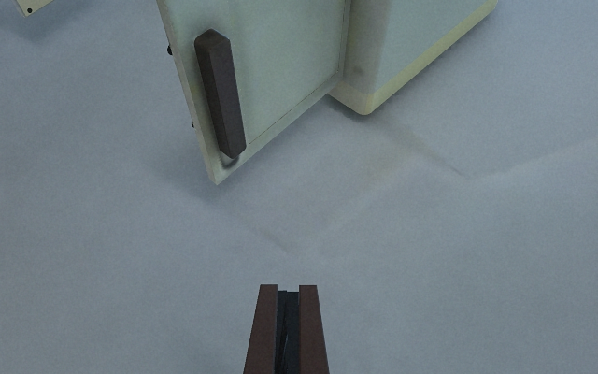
Input: Check which of pixel (141, 89) and pixel (139, 341) is farther from the camera.
A. pixel (141, 89) B. pixel (139, 341)
Output: A
Input: camera to pixel (206, 365) distance pls
A. 11 cm B. 24 cm C. 5 cm
Output: B
Input: What's the depth of pixel (324, 224) in this frame?
A. 93 cm B. 29 cm C. 51 cm
Output: B
Input: Estimate the distance from the camera to pixel (554, 86).
A. 36 cm B. 18 cm
Output: A
Input: What's the distance to pixel (11, 312) from the camera position?
A. 40 cm B. 25 cm
Output: B
Input: Checking: how far is pixel (245, 88) from my camera right now?
A. 38 cm B. 62 cm C. 14 cm D. 23 cm
Output: D
